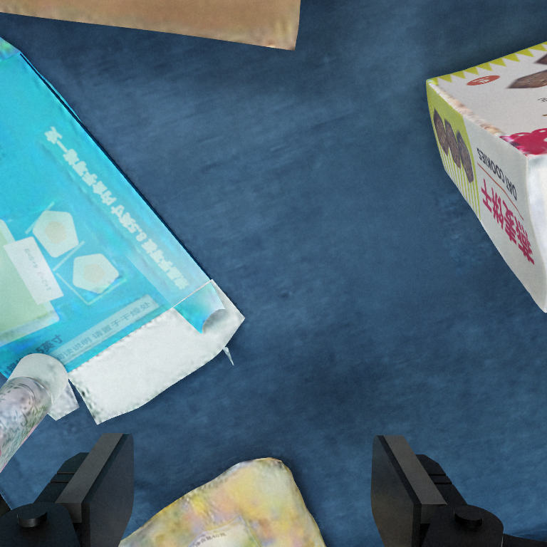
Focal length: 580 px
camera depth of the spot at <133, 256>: 33.4 centimetres.
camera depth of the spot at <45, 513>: 10.1 centimetres.
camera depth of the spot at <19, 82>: 29.5 centimetres.
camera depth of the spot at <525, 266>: 18.3 centimetres.
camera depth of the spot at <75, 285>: 34.5 centimetres.
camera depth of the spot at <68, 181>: 31.6 centimetres.
